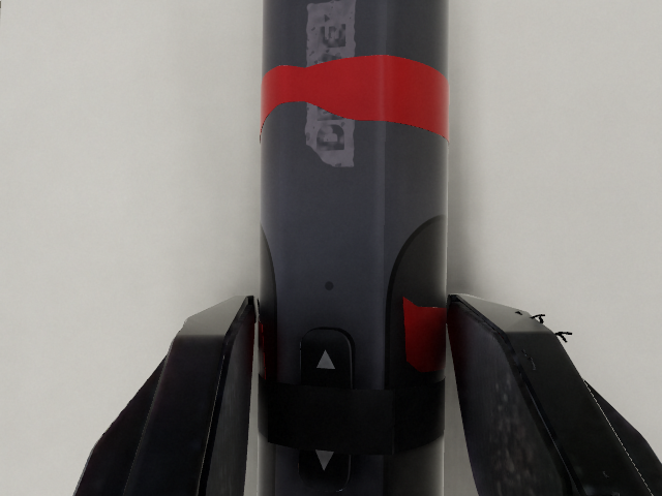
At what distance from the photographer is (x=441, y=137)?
95 mm

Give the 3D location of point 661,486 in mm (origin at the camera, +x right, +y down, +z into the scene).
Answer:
(37, 27, 63)

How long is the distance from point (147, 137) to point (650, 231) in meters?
0.13

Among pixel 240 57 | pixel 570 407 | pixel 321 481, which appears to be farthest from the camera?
pixel 240 57

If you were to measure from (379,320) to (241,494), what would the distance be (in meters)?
0.03

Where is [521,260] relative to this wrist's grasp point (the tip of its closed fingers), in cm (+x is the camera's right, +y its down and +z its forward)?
(3.9, -0.7, 2.2)

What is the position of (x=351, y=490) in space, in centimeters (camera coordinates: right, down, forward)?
(0.3, 3.7, 8.7)

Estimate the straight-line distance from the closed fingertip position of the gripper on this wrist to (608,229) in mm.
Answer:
62

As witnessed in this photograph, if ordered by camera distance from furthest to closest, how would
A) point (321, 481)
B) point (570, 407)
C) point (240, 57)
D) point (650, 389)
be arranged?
point (240, 57)
point (650, 389)
point (321, 481)
point (570, 407)

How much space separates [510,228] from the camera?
0.13 metres

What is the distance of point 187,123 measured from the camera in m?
0.15

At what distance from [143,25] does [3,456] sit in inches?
5.05

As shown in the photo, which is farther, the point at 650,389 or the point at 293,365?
the point at 650,389

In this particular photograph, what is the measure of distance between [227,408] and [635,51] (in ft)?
0.38

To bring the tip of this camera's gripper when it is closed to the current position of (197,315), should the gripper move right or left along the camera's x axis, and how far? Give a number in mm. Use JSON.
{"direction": "left", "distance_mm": 25}

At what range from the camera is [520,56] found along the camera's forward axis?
0.13 meters

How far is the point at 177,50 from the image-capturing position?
15.6cm

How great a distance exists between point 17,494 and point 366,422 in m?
0.12

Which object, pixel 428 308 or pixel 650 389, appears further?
pixel 650 389

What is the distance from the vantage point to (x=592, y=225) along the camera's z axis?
0.12 meters

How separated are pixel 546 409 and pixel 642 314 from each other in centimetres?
7.1

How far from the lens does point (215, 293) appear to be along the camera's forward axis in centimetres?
14.7

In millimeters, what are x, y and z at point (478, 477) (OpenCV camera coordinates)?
(22, 35, 85)

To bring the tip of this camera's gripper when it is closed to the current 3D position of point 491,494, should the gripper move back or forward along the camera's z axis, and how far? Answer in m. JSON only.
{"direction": "back", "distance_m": 0.027}

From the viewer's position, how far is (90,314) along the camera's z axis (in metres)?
0.16

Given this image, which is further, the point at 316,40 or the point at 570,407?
the point at 316,40

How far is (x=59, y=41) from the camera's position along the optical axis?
16.6cm
